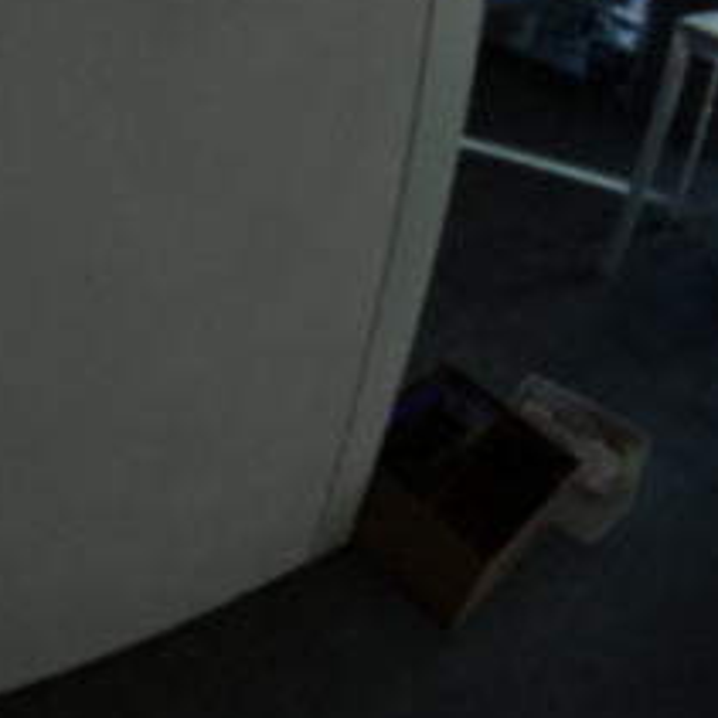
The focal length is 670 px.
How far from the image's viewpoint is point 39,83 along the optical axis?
0.46 metres

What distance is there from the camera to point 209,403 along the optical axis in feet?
2.79

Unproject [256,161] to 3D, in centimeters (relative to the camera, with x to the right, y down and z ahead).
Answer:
(-10.3, -20.4, 66.4)

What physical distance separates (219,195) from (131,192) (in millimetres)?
103

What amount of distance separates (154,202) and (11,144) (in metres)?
0.16

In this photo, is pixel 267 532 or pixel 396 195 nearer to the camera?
pixel 396 195

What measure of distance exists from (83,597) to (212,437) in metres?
0.36

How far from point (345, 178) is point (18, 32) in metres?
0.43

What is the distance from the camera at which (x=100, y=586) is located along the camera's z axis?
3.176 feet

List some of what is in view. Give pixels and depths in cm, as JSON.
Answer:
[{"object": "bin", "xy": [508, 478], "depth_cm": 155.6}]

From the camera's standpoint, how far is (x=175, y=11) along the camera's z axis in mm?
501

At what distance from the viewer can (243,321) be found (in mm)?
798

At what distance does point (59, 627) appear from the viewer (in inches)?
38.45

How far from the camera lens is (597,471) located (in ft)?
5.18

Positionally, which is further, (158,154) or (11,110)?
(158,154)

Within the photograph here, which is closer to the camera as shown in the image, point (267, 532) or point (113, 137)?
point (113, 137)

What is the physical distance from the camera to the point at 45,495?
757mm

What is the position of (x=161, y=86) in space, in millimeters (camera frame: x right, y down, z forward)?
(-169, -242, 537)
